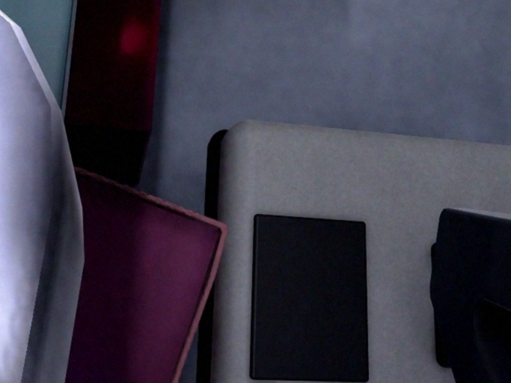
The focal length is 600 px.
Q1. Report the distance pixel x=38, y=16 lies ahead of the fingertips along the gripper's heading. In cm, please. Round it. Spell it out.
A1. thirteen centimetres

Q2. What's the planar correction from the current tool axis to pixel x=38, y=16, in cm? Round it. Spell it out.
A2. left by six centimetres / up by two centimetres

